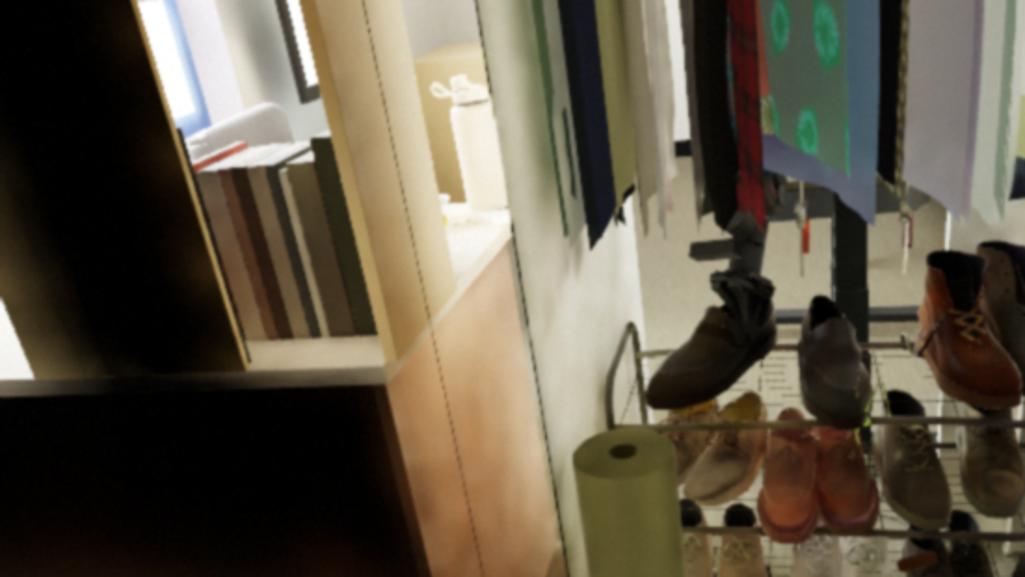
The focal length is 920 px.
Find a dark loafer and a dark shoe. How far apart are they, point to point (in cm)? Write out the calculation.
Dark loafer: pixel (730, 343), depth ≈ 153.9 cm
Dark shoe: pixel (962, 555), depth ≈ 162.1 cm
Difference in the image plane ≈ 56.4 cm
Depth difference = 162.1 - 153.9 = 8.2 cm
Distance = sqrt(difference in the image plane^2 + depth difference^2) = sqrt(56.4^2 + 8.2^2) = 57.0 cm
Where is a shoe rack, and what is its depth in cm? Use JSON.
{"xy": [609, 382], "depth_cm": 147.2}
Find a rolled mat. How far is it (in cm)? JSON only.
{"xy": [638, 462], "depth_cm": 121.7}
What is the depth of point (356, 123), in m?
1.12
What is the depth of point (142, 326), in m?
1.24
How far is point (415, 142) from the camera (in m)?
1.30
